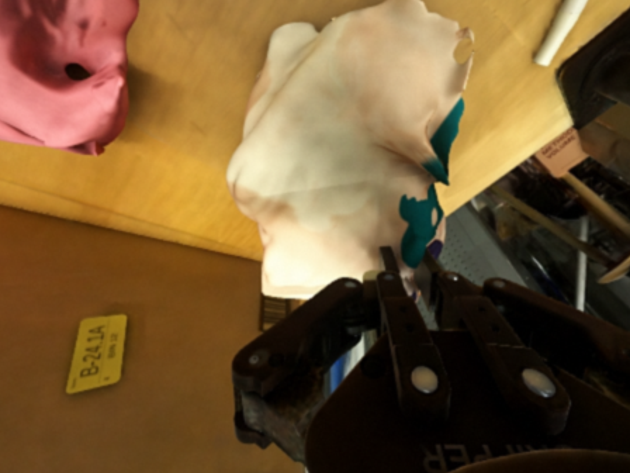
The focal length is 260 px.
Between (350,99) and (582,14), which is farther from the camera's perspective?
(582,14)

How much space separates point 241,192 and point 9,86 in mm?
115

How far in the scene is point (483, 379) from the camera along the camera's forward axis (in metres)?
0.07

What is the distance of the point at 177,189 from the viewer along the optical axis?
0.844 feet

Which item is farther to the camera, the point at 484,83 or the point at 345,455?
the point at 484,83

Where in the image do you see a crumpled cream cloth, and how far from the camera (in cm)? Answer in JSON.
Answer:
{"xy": [397, 103], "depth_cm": 11.2}

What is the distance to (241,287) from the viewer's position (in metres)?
0.32

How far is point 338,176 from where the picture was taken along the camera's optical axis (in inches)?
5.31

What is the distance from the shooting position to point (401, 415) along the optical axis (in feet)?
0.21

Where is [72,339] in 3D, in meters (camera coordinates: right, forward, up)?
(-0.164, 0.232, -0.067)

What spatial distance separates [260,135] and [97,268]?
220 millimetres

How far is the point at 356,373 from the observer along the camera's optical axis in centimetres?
7.8

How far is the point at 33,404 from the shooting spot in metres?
0.21

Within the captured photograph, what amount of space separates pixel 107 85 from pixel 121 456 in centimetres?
22.6

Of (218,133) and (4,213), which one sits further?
(4,213)

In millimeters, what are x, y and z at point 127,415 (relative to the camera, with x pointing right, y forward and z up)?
(-119, 222, -115)

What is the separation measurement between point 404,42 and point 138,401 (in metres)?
0.29

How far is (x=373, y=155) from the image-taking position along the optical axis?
0.13 metres
